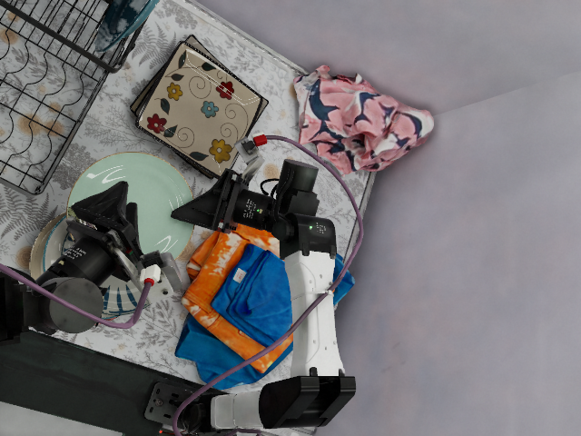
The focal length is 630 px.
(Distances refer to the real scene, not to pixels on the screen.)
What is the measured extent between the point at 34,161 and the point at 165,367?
0.456 m

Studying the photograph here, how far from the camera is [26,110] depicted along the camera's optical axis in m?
1.121

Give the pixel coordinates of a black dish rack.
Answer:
(101, 63)

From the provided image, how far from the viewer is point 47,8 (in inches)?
45.53

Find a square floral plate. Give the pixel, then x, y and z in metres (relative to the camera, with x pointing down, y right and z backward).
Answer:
(179, 104), at (-0.225, -0.220, -1.236)

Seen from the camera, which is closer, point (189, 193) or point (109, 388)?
point (189, 193)

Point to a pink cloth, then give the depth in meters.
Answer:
[335, 117], 1.389 meters

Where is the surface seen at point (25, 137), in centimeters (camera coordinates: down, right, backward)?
(-14.3, -47.2, -111.6)

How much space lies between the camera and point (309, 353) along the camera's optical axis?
2.811 feet

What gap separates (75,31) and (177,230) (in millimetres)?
460

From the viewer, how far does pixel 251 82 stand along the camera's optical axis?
4.478 ft

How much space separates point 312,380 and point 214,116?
63.6 centimetres

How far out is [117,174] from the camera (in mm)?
1006

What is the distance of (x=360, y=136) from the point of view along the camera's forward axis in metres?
1.388

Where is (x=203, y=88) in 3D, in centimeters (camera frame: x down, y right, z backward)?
(-26.2, -17.6, -126.9)

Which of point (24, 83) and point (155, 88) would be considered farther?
point (155, 88)

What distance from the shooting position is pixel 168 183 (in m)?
1.023

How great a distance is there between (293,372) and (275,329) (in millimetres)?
372

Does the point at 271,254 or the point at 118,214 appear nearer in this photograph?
the point at 118,214

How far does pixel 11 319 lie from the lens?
0.677 m
